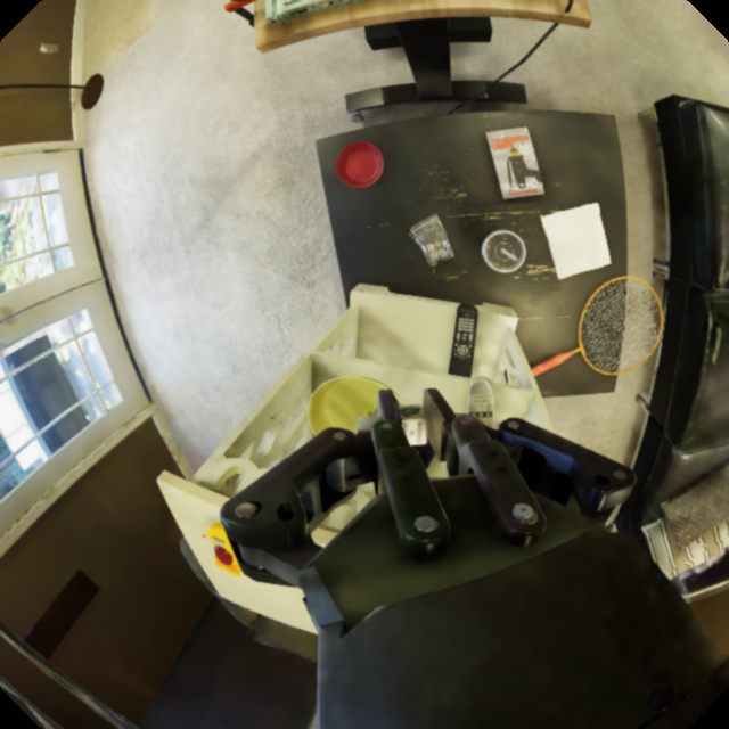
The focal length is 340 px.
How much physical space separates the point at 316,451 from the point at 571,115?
37.04 inches

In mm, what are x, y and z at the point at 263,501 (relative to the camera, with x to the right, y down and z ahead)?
(-27, 37, 83)

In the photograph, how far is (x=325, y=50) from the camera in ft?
2.921

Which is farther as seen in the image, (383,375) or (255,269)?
(255,269)

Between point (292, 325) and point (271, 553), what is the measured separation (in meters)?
1.424

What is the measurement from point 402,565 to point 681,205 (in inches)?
51.45

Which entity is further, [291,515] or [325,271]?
[325,271]

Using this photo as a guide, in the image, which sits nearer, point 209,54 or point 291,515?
point 291,515

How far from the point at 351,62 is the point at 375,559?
1.449 metres

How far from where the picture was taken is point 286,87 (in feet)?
3.244

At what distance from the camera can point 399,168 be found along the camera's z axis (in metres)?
0.732

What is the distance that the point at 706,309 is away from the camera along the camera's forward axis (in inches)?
25.39

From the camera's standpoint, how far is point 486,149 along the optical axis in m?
0.658

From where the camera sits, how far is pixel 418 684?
0.083 ft

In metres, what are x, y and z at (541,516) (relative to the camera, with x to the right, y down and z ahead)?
(0.044, 0.038, 0.069)

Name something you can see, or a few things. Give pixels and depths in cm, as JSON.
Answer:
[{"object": "white napkin", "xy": [570, 235], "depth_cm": 69.1}, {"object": "red bowl", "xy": [355, 156], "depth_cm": 74.0}, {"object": "black remote", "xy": [458, 362], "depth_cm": 80.0}, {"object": "paperback book", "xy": [518, 161], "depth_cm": 63.3}, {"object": "orange badminton racket", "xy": [543, 365], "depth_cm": 83.6}, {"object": "small clear bag", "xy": [433, 251], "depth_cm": 78.9}]

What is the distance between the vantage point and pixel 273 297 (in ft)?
4.634

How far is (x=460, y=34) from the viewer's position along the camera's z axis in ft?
2.242
